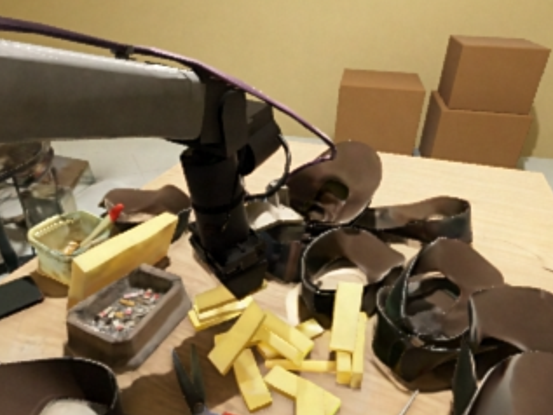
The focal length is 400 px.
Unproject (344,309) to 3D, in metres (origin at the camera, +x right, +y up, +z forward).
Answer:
(0.088, -0.138, 0.530)

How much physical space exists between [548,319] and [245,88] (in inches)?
18.57

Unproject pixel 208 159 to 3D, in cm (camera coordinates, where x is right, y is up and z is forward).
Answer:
(-6.7, 4.5, 38.2)

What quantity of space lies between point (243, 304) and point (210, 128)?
0.319 metres

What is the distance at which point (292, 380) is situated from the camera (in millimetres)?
483

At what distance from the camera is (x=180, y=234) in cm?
74.9

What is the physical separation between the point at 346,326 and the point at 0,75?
17.70 inches

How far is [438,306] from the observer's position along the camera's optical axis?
1.954 feet

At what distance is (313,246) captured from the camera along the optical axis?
0.636m

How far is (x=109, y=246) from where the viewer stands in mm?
573

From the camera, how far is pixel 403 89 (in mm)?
2116

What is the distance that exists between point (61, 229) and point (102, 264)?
0.593 feet

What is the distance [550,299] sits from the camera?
526 millimetres

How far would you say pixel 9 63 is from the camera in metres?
0.199

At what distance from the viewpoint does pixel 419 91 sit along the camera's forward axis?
2105mm

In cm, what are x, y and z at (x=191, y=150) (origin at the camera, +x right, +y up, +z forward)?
(-8.8, 5.6, 40.2)

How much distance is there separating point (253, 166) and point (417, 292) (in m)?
0.341
